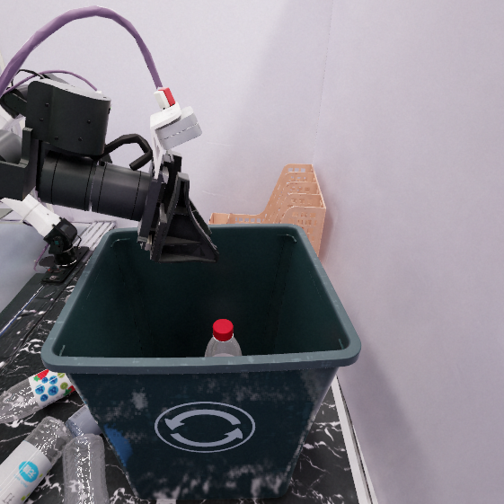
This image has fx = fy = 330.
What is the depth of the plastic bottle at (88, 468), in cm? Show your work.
Real span ≈ 6.2 cm
Edge pixels: (63, 469), (105, 468)
Apparent span = √((105 - 63)² + (469 - 468)²) = 42 px
Distance = focal length × real span / apparent span = 330 × 6.2 / 42 = 48.7 cm
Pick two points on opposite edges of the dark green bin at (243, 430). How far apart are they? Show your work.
Real span ≈ 29.0 cm
Edge pixels: (42, 361), (355, 361)
Apparent span = 355 - 42 = 313 px
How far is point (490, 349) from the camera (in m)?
0.311
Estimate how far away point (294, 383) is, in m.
0.331
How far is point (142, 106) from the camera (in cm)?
107.9
